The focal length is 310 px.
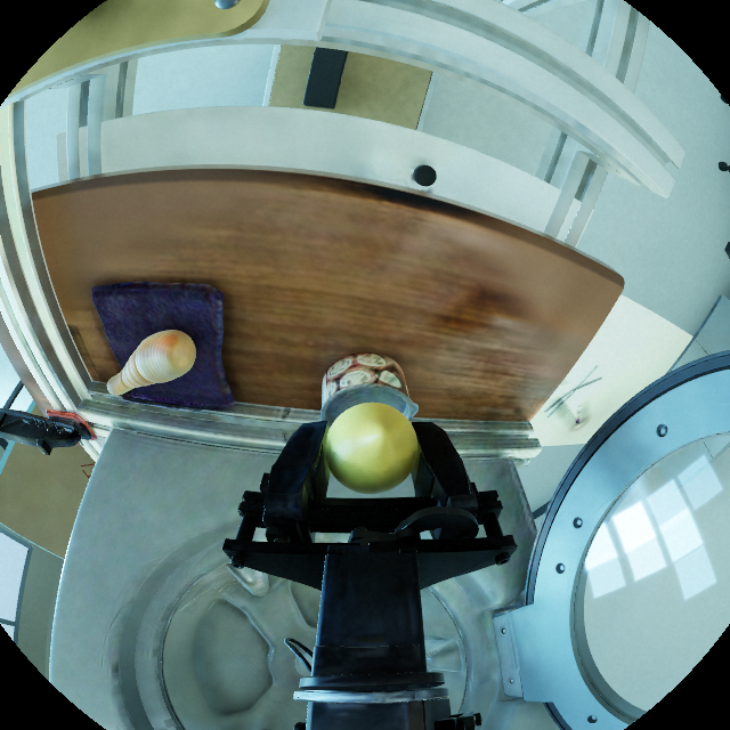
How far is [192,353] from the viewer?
0.519ft

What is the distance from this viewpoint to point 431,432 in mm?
129

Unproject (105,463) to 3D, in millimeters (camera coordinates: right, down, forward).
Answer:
(-206, 78, 175)

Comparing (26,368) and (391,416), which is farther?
(26,368)

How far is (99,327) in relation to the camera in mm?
180

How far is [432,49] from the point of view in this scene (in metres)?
0.069

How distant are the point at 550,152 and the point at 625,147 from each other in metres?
0.087

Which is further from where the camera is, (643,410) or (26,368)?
(26,368)

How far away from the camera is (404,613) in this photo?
6.2cm

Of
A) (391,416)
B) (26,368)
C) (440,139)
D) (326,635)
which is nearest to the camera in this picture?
(326,635)

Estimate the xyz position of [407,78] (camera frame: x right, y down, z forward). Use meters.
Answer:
(0.095, -0.637, 0.469)

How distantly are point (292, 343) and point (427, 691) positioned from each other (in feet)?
0.659

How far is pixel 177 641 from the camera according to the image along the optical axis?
142 millimetres

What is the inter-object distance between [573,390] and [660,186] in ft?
5.601

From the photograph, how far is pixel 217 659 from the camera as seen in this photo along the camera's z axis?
0.560ft

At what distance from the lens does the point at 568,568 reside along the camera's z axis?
12.9 centimetres

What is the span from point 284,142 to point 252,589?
1.059ft
